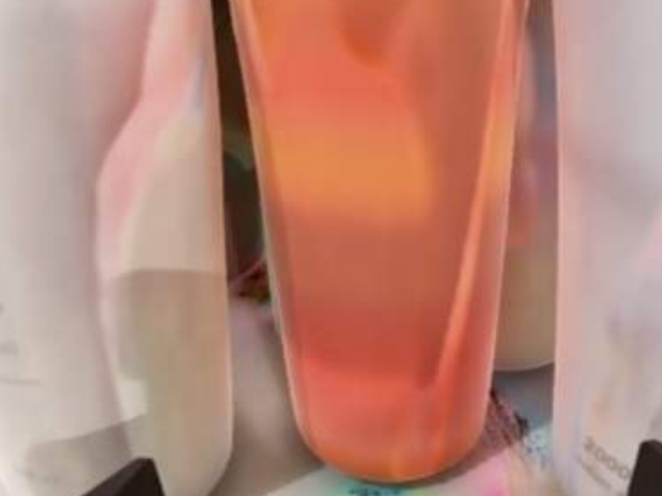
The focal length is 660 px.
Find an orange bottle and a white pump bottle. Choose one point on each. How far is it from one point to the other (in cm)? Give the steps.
Orange bottle: at (400, 120), depth ≈ 14.6 cm
White pump bottle: at (79, 90), depth ≈ 12.6 cm
Offset across the image ≈ 6.8 cm
Depth offset = 14.6 − 12.6 = 2.0 cm
Total distance = √(offset across the image² + depth offset²) = √(6.8² + 2.0²) = 7.1 cm
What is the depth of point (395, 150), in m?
0.150
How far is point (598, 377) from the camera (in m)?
0.166
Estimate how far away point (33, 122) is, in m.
0.125
